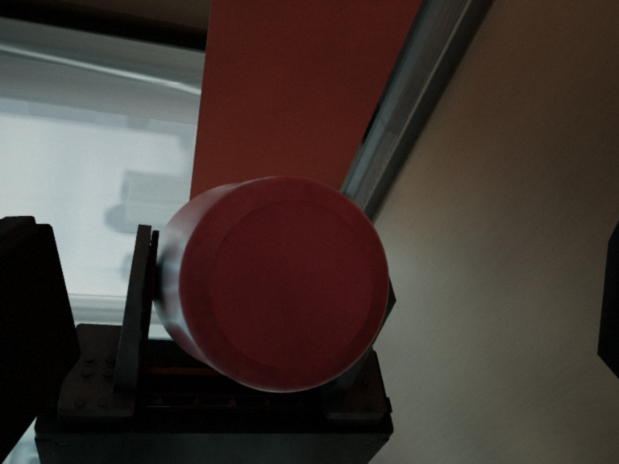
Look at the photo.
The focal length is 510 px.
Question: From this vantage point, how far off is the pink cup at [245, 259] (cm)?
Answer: 12.7 centimetres

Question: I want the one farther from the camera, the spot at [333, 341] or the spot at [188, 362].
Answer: the spot at [188, 362]

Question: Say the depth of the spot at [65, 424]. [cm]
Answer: 19.9 centimetres

